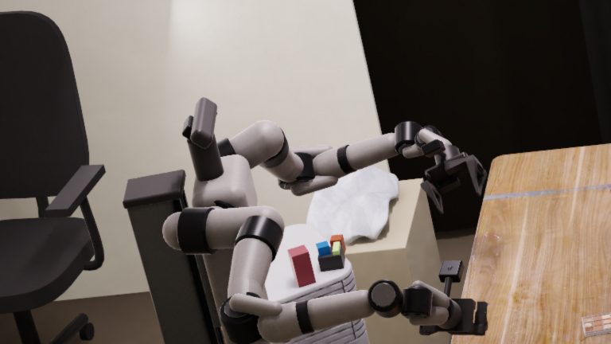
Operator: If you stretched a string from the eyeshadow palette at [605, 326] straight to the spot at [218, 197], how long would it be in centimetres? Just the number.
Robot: 83
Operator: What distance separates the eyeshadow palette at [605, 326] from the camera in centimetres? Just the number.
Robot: 418
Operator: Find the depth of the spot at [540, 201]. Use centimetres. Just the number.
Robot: 474
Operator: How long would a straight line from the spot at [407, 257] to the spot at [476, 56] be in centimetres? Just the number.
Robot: 93
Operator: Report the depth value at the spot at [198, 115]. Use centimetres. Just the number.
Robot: 429
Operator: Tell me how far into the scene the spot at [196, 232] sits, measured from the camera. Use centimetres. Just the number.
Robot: 421
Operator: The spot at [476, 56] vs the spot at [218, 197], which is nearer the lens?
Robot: spot at [218, 197]
